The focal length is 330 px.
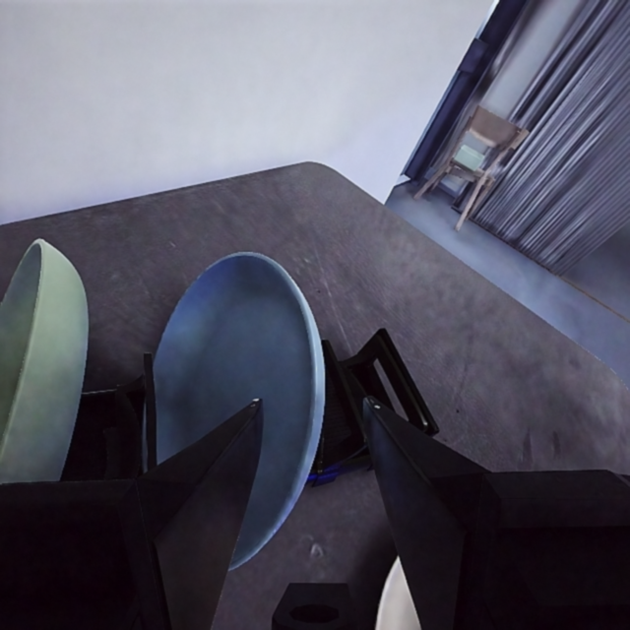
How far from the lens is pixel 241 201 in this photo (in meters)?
0.558

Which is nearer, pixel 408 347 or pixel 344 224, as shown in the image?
pixel 408 347

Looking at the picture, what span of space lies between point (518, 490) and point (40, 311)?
0.160m

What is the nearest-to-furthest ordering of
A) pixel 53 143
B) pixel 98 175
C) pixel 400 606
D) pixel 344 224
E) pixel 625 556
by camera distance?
1. pixel 625 556
2. pixel 400 606
3. pixel 53 143
4. pixel 98 175
5. pixel 344 224

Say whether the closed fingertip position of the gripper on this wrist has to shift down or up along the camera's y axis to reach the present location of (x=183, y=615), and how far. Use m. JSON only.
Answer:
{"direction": "down", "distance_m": 0.023}

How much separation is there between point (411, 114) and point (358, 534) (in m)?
1.125

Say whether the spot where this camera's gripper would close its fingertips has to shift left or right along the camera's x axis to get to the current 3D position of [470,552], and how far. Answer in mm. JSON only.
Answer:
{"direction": "right", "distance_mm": 28}

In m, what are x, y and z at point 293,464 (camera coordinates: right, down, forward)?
(-0.012, 0.084, 0.185)

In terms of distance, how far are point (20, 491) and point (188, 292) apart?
0.776 feet

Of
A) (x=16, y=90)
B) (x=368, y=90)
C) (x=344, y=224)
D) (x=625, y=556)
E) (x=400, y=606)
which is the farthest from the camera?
(x=368, y=90)

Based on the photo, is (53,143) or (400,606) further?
(53,143)

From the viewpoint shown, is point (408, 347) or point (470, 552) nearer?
point (470, 552)

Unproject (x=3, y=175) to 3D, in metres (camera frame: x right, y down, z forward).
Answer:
(-0.328, -0.147, 0.347)

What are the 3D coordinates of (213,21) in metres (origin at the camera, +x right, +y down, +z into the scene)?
(-0.125, -0.360, 0.404)

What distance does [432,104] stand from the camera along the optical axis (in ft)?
3.588

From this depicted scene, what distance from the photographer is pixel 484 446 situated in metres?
0.393

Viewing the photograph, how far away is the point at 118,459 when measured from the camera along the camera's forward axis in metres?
0.252

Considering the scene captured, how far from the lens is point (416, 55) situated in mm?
815

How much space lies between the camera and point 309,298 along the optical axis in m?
0.458

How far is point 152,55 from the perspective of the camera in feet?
1.242

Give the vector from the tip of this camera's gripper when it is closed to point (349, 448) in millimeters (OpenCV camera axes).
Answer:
(30, 74, 147)

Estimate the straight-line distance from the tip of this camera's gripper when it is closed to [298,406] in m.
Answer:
0.066

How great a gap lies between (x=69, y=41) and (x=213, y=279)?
0.285 m

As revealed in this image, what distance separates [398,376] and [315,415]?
182mm

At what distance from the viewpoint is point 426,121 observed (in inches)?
45.34

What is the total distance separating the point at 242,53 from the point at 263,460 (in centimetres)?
52.8

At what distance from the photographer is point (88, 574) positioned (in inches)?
2.02
